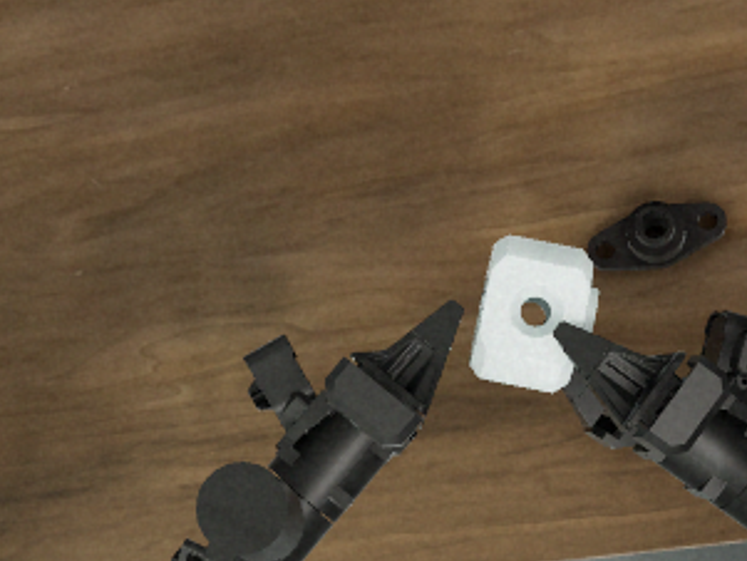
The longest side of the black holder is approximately 0.1m.
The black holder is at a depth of 1.7m.
